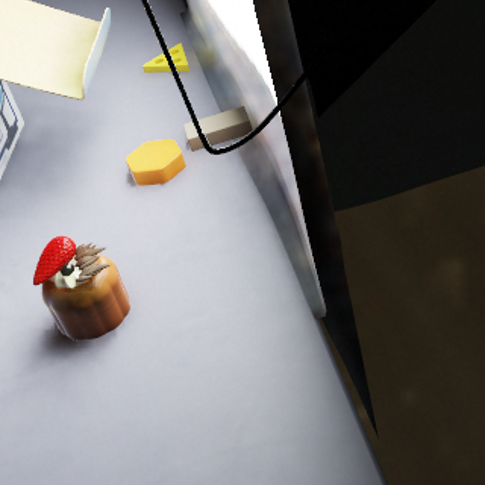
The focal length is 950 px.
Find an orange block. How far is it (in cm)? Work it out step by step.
Position in the image: (165, 165)
Opposite edges: (130, 172), (181, 152)
Apparent size = sqrt((181 - 130)^2 + (172 - 152)^2) = 55 px
Real size: about 4.8 cm
Depth = focal length * real size / apparent size = 950 * 4.8 / 55 = 82.9 cm
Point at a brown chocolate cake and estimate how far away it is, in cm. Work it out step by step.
Position in the image: (81, 306)
Opposite edges: (56, 237), (104, 334)
Apparent size = sqrt((104 - 56)^2 + (334 - 237)^2) = 108 px
Real size: about 7.9 cm
Depth = focal length * real size / apparent size = 950 * 7.9 / 108 = 69.5 cm
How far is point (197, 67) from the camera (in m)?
0.99
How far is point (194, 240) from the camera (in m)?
0.76
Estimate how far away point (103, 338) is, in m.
0.69
